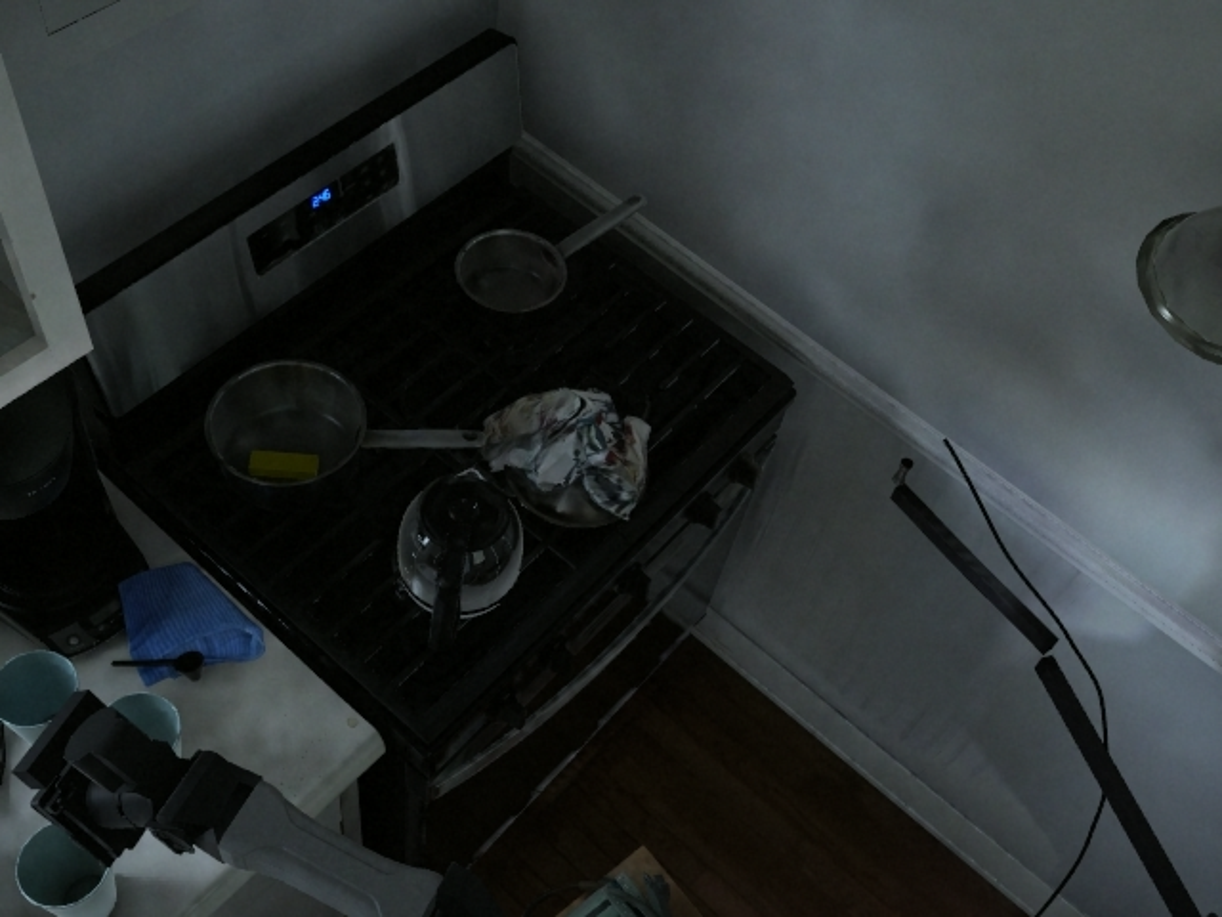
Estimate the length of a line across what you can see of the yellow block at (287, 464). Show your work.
Physical size ~ 8.5 cm
Edge pixels: (250, 462), (318, 467)
Size in pixels = sqrt((318 - 250)**2 + (467 - 462)**2) = 68 px
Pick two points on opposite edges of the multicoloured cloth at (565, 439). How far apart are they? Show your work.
Physical size ~ 22.2 cm
Edge pixels: (489, 416), (647, 465)
Size in pixels = sqrt((647 - 489)**2 + (465 - 416)**2) = 165 px
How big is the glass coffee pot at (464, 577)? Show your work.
Physical size ~ 17.1 cm
Edge pixels: (409, 594), (509, 502)
Size in pixels = sqrt((509 - 409)**2 + (594 - 502)**2) = 136 px
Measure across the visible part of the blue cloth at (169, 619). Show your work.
Physical size ~ 13.1 cm
Edge pixels: (126, 627), (238, 608)
Size in pixels = sqrt((238 - 126)**2 + (627 - 608)**2) = 114 px
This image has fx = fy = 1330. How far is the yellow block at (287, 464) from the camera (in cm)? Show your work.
Distance = focal length * physical size / size in pixels = 1330 * 8.5 / 68 = 166.2 cm
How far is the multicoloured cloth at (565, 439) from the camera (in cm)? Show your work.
Distance = focal length * physical size / size in pixels = 1330 * 22.2 / 165 = 178.9 cm
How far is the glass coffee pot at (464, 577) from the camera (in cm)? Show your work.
Distance = focal length * physical size / size in pixels = 1330 * 17.1 / 136 = 167.2 cm
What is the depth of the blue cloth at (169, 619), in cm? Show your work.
Distance = focal length * physical size / size in pixels = 1330 * 13.1 / 114 = 152.8 cm
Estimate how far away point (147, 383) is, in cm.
163.5
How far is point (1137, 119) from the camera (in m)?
1.41
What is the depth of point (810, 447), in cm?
211.2
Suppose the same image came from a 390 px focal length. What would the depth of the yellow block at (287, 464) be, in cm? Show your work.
Distance = focal length * physical size / size in pixels = 390 * 8.5 / 68 = 48.8 cm
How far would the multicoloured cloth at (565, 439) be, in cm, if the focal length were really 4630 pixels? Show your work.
Distance = focal length * physical size / size in pixels = 4630 * 22.2 / 165 = 622.9 cm
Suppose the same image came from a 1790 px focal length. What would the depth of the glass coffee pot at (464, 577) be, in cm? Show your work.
Distance = focal length * physical size / size in pixels = 1790 * 17.1 / 136 = 225.1 cm
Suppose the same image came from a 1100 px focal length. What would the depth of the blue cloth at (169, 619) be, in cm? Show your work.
Distance = focal length * physical size / size in pixels = 1100 * 13.1 / 114 = 126.4 cm
